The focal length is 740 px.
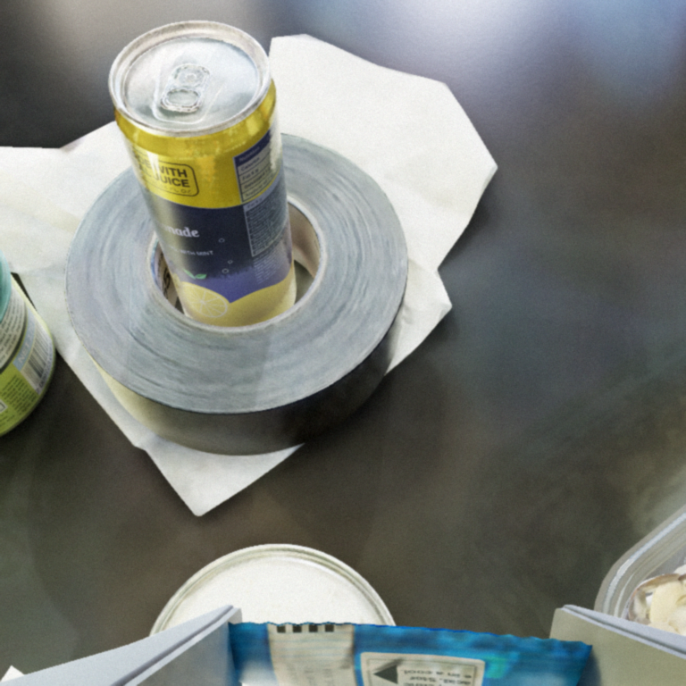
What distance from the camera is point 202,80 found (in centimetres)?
25.3

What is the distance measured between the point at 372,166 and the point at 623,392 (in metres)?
0.182

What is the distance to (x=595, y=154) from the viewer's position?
0.427m

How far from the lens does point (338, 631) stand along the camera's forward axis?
3.98 inches

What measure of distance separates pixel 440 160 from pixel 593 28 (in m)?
0.165

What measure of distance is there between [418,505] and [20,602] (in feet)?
0.561

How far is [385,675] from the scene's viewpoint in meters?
0.107

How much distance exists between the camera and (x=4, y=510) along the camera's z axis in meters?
0.325

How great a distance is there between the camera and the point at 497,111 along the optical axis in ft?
1.460

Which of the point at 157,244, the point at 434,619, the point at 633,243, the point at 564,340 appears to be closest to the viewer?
the point at 434,619

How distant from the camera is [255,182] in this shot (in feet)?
0.884

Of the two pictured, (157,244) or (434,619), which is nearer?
(434,619)

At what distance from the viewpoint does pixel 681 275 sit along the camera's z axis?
386 millimetres

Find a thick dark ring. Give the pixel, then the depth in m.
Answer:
[332,211], 0.347 m

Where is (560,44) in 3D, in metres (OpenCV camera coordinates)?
(0.139, -0.191, 0.475)

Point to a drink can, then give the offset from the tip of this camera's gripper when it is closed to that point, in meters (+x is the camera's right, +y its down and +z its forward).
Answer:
[239,252], offset (-0.049, -0.081, 0.179)

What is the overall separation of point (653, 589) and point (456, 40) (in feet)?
1.162

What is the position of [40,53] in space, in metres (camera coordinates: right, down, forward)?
(-0.193, -0.185, 0.472)

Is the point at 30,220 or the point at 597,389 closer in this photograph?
the point at 597,389
